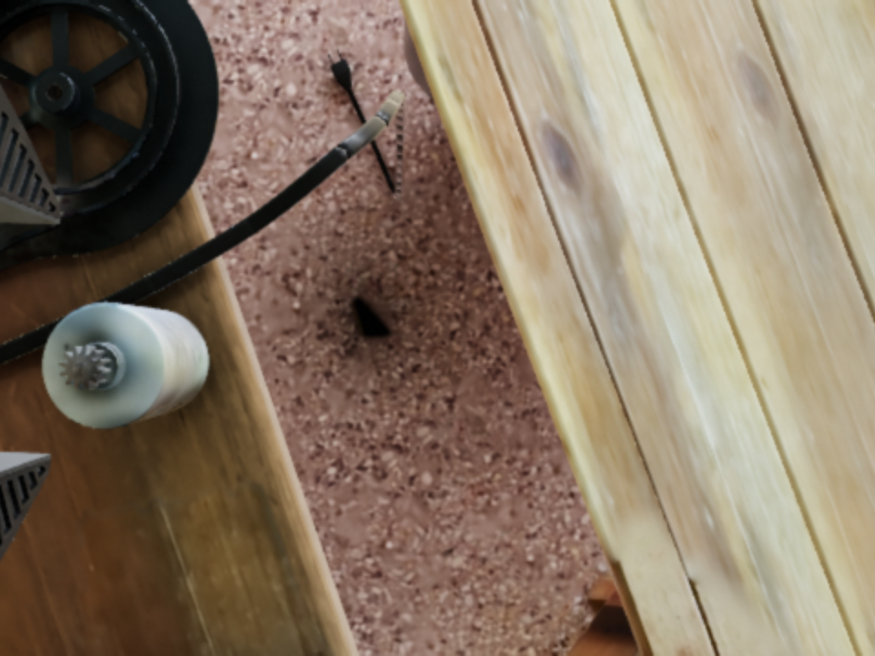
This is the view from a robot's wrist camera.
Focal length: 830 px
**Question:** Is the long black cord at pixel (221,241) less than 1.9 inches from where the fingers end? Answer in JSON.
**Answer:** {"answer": false}

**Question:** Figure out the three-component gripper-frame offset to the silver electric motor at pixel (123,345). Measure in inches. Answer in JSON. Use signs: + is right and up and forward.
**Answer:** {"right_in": 0.7, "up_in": -0.1, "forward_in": 1.2}

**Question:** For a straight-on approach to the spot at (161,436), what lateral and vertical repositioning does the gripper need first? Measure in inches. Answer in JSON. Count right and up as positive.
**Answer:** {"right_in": 0.5, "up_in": -1.4}

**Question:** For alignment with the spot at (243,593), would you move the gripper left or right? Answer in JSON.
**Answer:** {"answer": "right"}

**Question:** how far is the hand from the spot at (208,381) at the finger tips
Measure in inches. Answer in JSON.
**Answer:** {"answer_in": 3.9}

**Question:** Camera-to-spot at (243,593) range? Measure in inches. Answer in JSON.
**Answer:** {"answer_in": 11.5}

